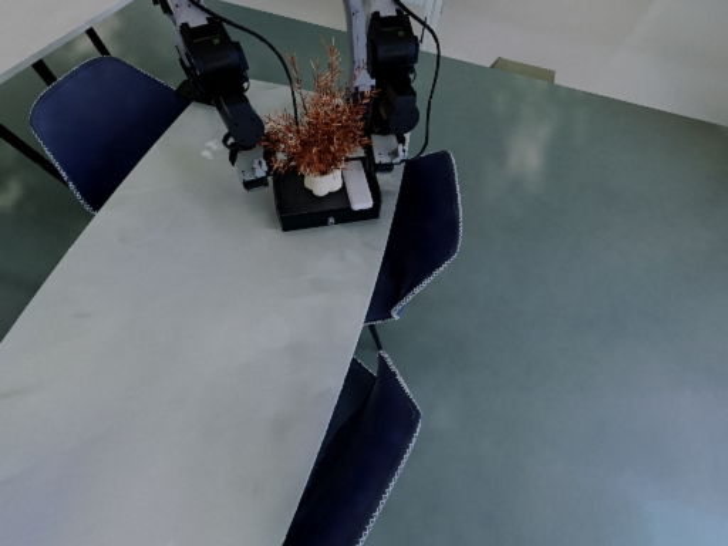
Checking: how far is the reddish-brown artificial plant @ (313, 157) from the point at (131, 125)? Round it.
78 centimetres
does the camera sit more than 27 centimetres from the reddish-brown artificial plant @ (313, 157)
Yes
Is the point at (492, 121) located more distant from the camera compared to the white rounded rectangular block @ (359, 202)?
Yes
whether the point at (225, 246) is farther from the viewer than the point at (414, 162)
No
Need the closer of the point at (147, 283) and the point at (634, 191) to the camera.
The point at (147, 283)
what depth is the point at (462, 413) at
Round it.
130 centimetres
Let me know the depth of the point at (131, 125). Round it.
100 centimetres
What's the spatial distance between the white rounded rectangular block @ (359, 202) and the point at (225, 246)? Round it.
33 centimetres
